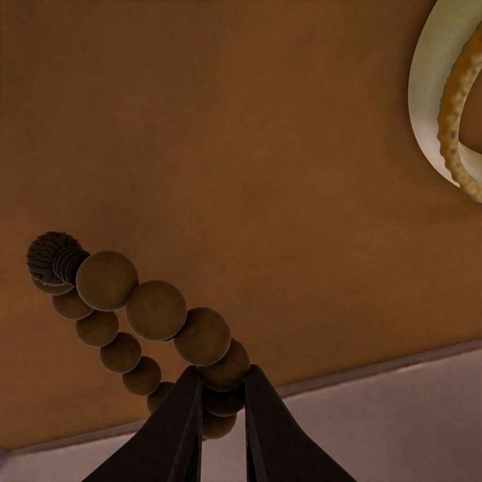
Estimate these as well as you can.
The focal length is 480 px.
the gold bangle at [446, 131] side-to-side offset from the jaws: 0.052 metres right
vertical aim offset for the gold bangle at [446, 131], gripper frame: 0.055 metres up
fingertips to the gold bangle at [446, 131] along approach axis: 0.023 metres
